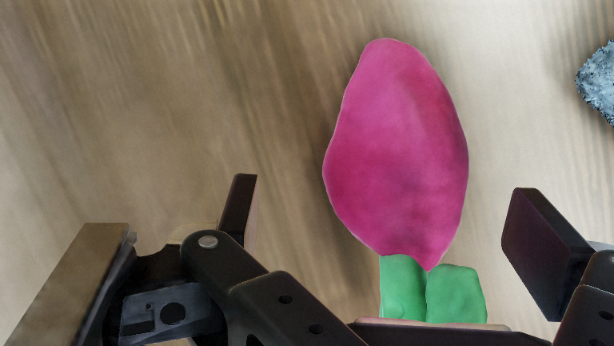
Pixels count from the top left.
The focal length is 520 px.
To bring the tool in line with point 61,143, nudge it left.
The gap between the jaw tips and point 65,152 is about 12 cm.
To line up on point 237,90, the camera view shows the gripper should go up.
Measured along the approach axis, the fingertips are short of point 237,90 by 4 cm.
